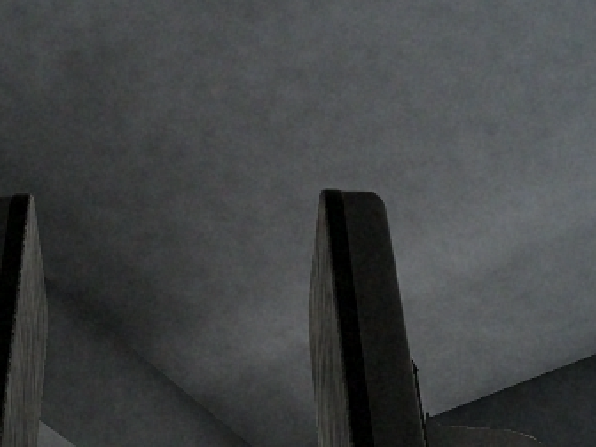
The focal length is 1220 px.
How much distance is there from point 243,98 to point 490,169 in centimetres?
5.2

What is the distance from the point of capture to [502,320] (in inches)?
10.91

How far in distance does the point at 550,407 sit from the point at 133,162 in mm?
115

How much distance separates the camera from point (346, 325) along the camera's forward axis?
10.9cm

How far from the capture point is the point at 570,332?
0.28m

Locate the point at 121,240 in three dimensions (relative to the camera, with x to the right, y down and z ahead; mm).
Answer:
(-37, 4, 253)

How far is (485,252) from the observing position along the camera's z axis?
10.27 inches

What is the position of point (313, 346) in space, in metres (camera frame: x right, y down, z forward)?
(0.002, 0.013, 0.131)

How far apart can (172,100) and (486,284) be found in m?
0.08

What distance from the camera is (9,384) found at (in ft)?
0.34

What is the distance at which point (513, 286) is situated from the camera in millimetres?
269

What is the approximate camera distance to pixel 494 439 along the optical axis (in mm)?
105

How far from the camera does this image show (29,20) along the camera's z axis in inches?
8.34

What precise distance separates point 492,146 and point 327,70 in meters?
0.04

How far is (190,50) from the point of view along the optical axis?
8.60 inches

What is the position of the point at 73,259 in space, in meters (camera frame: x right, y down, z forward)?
(-0.048, 0.008, 0.257)

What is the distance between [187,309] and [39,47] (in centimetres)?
7.7

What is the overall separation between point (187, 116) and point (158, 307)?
0.185ft
